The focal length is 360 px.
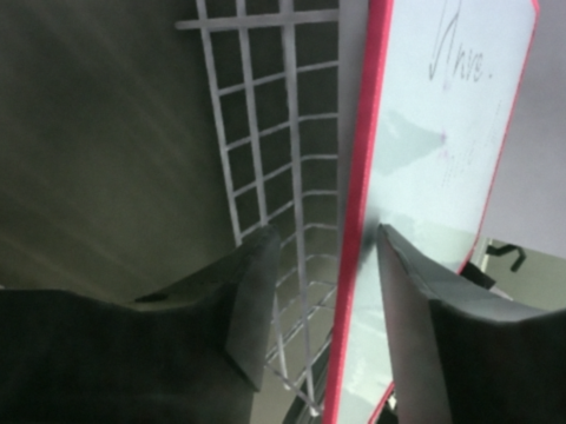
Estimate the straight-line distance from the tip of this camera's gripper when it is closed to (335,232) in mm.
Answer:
264

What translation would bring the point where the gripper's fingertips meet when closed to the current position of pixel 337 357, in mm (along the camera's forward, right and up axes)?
(6, 6, -58)

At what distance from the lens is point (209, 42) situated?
175mm

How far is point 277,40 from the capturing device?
0.25 meters

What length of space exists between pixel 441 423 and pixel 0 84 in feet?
0.58

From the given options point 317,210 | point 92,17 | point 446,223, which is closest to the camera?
point 92,17

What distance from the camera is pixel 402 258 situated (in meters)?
0.10

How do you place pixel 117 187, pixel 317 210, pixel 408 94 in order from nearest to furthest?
pixel 408 94 → pixel 117 187 → pixel 317 210

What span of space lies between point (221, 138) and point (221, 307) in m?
0.13

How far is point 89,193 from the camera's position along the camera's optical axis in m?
0.18

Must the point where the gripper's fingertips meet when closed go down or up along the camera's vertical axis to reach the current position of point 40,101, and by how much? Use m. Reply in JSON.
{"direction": "up", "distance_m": 0.047}

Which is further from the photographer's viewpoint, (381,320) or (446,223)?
(446,223)

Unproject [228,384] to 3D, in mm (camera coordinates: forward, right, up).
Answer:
(92, -14, -44)

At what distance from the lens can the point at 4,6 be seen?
0.14 metres

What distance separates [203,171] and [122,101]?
0.206 feet

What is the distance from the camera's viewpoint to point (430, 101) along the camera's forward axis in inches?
6.32

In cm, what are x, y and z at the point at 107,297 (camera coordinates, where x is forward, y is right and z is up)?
(19.8, -9.2, -4.5)

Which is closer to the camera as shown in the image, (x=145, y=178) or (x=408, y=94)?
(x=408, y=94)

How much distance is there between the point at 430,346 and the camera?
0.07 m

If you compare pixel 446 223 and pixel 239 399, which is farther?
pixel 446 223

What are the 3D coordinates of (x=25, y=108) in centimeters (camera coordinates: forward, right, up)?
(14.8, -9.9, 4.0)

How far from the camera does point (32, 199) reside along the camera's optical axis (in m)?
0.16

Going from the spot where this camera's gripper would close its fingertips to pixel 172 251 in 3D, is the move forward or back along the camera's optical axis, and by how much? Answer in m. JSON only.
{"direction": "forward", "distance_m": 0.083}

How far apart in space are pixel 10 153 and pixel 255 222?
159 millimetres

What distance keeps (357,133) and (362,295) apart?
7.3 cm

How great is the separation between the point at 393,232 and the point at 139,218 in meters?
0.14

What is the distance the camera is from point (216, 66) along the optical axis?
0.21 m
